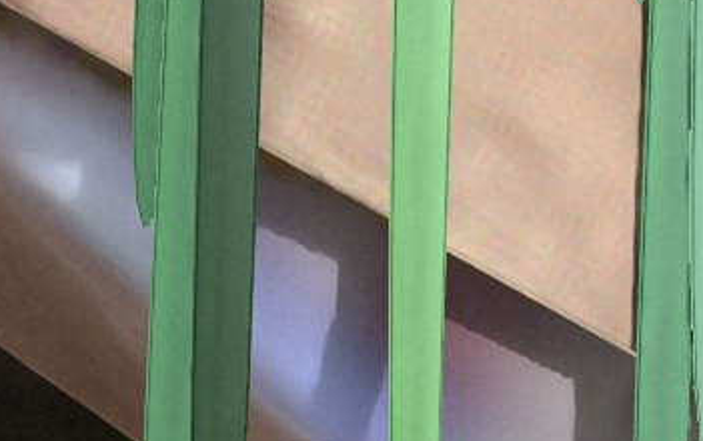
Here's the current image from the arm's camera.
Prompt: How far does the green leaf seen at <419, 275> sit from the green onion stalk seen at <197, 331>? (Unit: meters) Just the number.
Response: 0.020

Prompt: What's the z-distance of the green onion stalk seen at <197, 331> from the camera? (Unit: meters) Just the number.
Response: 0.127

Prompt: The point at <227, 281> — depth? (Unit: meters) Just the number.
Response: 0.127

Prompt: What is the true 3D distance from the point at <485, 305> to the point at <227, 281>? (Unit: meters) Just the number.
Response: 0.027

Prompt: is the camera less than 0.3 m away from the green leaf seen at <419, 275>
Reply YES or NO.
Response: YES.

Prompt: Using depth, how far is the point at <255, 99> from the point at <479, 179>? (Unit: meters) Just the number.
Response: 0.021

Prompt: Tell me the distance from the viewpoint to the point at <571, 175>. (Unit: meters) Just the number.
Response: 0.130

Prompt: What's the camera depth reading for the point at <57, 147>? (Unit: meters) Just the number.
Response: 0.149

